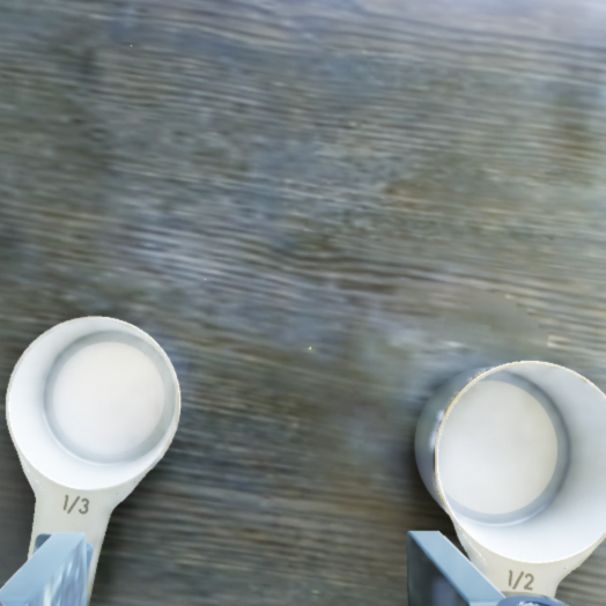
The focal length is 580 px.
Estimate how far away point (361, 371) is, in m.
0.25
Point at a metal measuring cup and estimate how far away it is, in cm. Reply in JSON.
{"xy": [109, 415], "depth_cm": 24.1}
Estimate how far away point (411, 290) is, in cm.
24.9
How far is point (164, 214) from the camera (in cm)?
25.1
